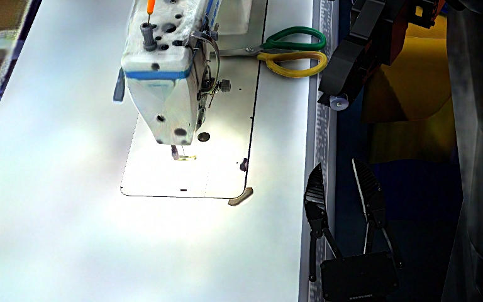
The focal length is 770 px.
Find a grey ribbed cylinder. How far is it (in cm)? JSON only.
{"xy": [144, 30], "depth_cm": 91.8}
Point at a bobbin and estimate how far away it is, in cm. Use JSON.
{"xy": [336, 105], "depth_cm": 85.4}
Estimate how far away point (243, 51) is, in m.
1.24
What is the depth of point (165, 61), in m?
0.93
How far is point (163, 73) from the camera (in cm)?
94.2
